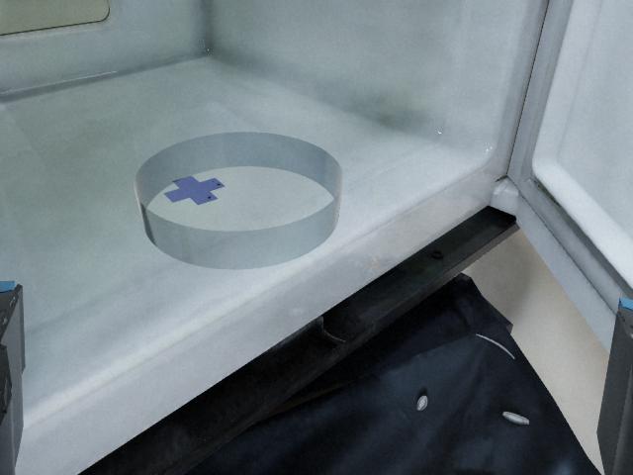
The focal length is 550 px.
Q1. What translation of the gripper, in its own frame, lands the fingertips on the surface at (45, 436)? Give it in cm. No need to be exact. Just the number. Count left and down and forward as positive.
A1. [8, 5, 3]

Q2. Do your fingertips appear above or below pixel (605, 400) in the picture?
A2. Above.

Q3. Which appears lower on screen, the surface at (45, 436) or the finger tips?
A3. The surface at (45, 436).

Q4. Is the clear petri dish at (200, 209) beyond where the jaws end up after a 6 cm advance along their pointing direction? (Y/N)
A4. Y.

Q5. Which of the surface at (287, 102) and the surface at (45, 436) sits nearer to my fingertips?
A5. surface at (45, 436)

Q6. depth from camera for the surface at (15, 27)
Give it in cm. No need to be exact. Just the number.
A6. 35

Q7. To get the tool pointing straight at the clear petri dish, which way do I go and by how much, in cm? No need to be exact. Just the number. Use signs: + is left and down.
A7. [5, 0]

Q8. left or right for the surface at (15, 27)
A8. left

